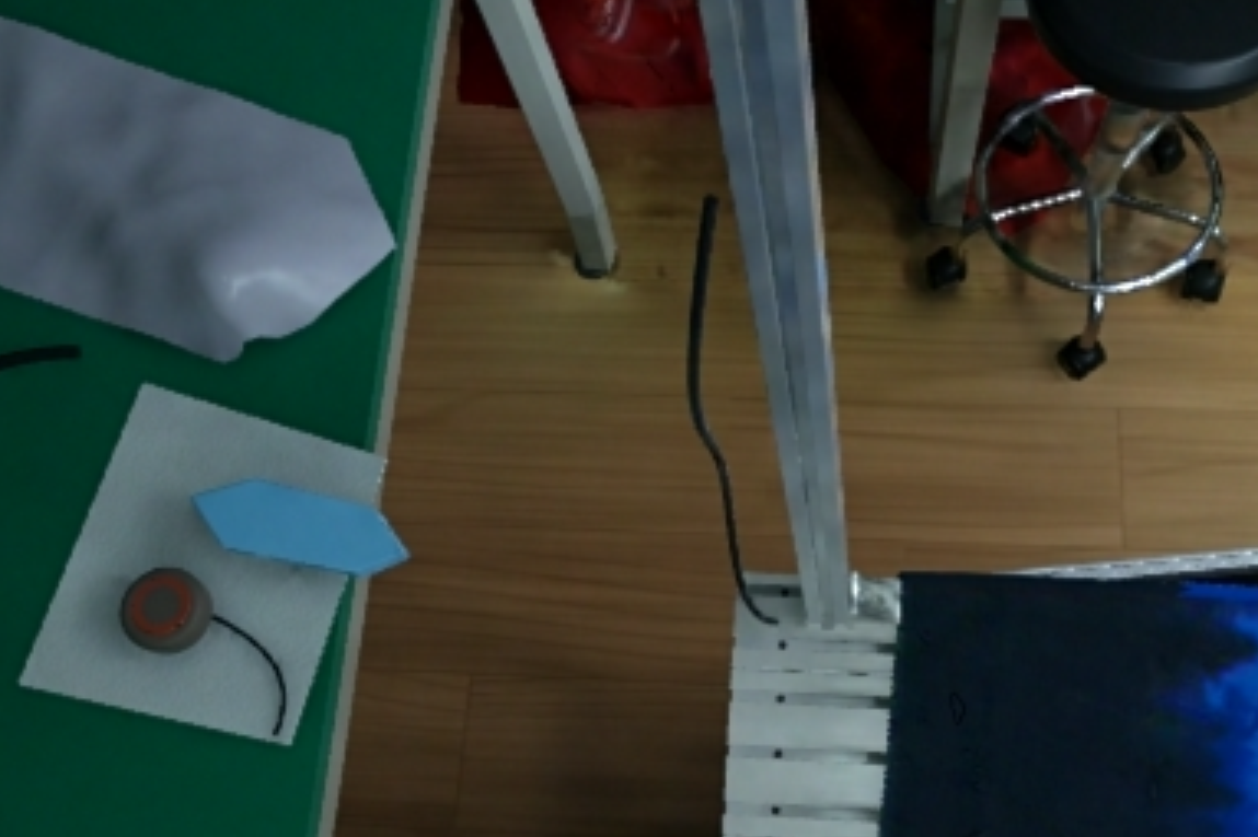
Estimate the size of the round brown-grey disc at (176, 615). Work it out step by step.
True span ≈ 6.5 cm
Edges: (127, 591), (206, 630)
Apparent span = √((206 - 127)² + (630 - 591)²) = 88 px
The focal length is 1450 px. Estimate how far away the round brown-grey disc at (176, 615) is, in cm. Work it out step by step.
Distance from the camera = focal length · true span / apparent span = 1450 · 6.5 / 88 = 107.1 cm
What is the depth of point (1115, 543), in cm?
184.1
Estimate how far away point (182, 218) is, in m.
1.159
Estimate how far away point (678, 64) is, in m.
2.055
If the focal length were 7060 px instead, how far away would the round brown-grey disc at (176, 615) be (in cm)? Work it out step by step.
Distance from the camera = focal length · true span / apparent span = 7060 · 6.5 / 88 = 521.5 cm
